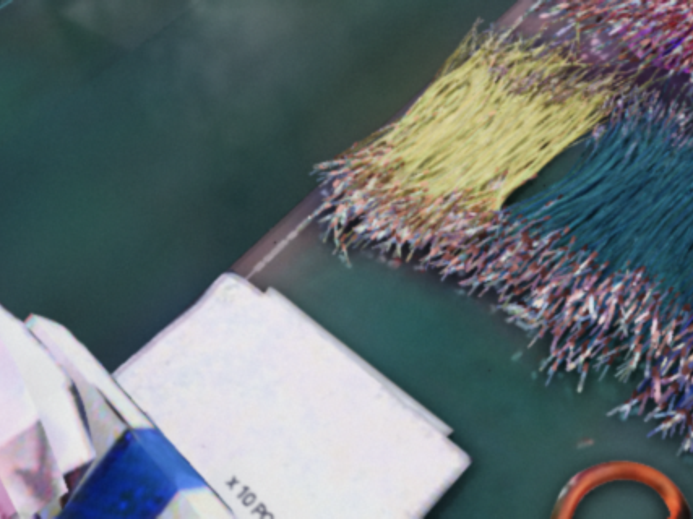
1. Find which of pixel x=273, y=302 and pixel x=669, y=377 lies farther from the camera.
Pixel x=273, y=302.
2. From the camera's point of view, is pixel x=419, y=146 or pixel x=635, y=307 farther away?
Pixel x=419, y=146.
3. Of pixel x=232, y=437 and pixel x=344, y=159, which sits deeper in the scene?
Pixel x=344, y=159.
4. I'd like the distance from the camera to pixel x=198, y=488. Round it.
13 in.
